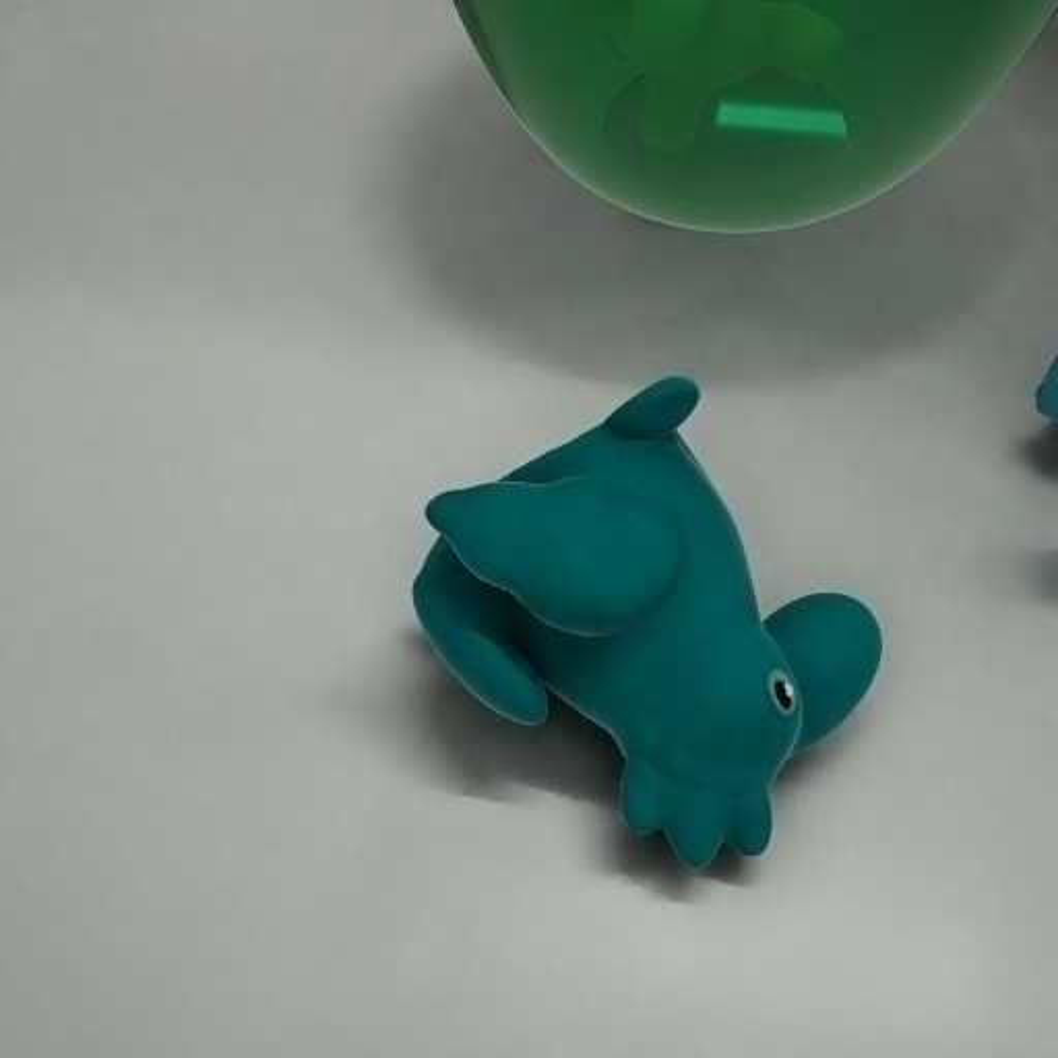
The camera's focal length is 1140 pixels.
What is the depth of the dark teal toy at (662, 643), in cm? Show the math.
Real size ≈ 6.5 cm
Edges: (524, 463), (770, 784)
Apparent size = √((770 − 524)² + (784 − 463)²) = 404 px
Depth = focal length × real size ÷ apparent size = 1140 × 6.5 ÷ 404 = 18.3 cm
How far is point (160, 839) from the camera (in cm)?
20.2
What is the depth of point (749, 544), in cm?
23.0
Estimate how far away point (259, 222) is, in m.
0.294
